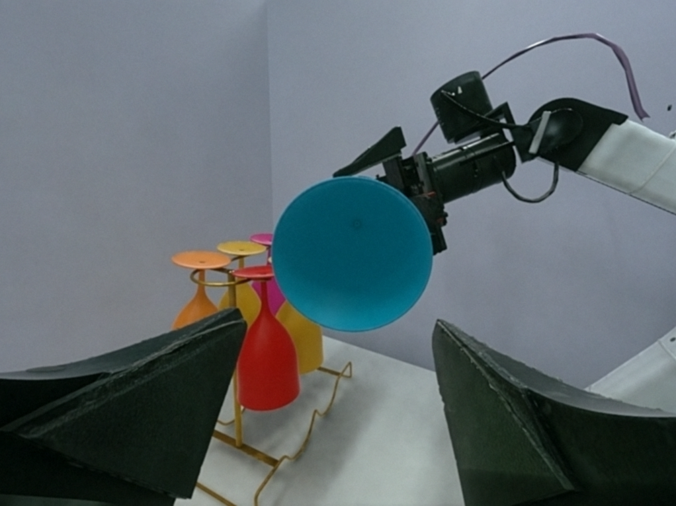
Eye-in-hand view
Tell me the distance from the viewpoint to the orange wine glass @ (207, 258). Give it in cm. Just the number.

44.6

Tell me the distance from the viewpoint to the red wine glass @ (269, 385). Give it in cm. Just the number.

37.5

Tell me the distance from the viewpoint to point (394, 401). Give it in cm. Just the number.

65.5

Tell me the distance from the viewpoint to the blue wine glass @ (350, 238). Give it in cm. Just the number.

25.8

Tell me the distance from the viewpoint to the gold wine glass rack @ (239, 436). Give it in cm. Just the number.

47.9

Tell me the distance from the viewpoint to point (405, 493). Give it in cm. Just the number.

46.6

